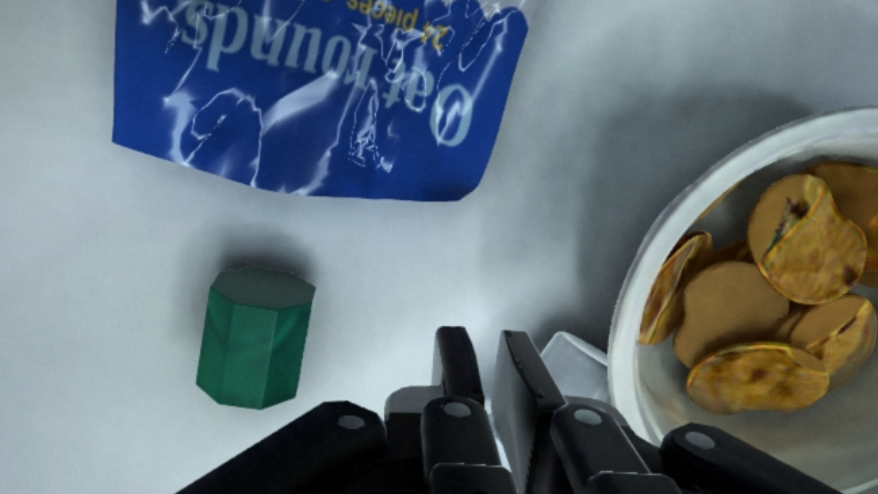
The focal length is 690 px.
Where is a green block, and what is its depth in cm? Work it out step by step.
Location: (253, 306)
Opposite edges: (244, 407), (266, 268)
Span in pixels = √((266 - 244)² + (407 - 268)²) = 141 px
Real span ≈ 5.3 cm
Depth = focal length × real span / span in pixels = 690 × 5.3 / 141 = 25.9 cm
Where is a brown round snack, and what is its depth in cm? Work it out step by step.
Location: (743, 310)
Opposite edges: (680, 325), (773, 289)
Span in pixels = √((773 - 680)² + (325 - 289)²) = 100 px
Real span ≈ 3.6 cm
Depth = focal length × real span / span in pixels = 690 × 3.6 / 100 = 24.8 cm
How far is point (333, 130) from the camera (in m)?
0.227
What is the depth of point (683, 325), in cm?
26.6
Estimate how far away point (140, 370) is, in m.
0.281
